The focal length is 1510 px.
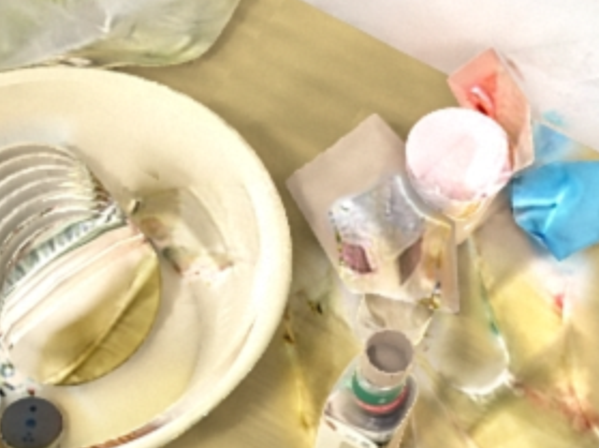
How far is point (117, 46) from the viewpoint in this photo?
47.63 inches

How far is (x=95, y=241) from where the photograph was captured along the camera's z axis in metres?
1.16

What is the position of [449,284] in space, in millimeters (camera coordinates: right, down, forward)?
(118, 48, 1207)

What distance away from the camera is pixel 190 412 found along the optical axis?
103.0 cm

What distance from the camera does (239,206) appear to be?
1.15m

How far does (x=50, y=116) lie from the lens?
117.8 centimetres

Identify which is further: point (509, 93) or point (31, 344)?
point (509, 93)

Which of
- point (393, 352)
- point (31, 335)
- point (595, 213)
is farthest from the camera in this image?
point (595, 213)

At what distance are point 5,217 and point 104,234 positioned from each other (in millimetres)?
79

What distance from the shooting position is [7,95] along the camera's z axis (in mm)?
1153

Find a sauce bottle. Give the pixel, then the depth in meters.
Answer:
(372,423), 1.053 meters

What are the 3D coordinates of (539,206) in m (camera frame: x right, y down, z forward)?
(0.196, -0.014, 1.263)

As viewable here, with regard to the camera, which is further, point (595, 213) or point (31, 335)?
point (595, 213)

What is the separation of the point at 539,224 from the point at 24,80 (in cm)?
43.4

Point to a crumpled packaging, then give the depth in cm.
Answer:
(393, 247), 121.0 cm

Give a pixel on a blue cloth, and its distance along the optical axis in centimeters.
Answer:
(557, 213), 126.2 centimeters

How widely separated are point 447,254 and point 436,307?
0.04m

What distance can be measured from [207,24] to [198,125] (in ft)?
0.59

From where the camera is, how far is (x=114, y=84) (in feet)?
3.80

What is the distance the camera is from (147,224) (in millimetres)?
1240
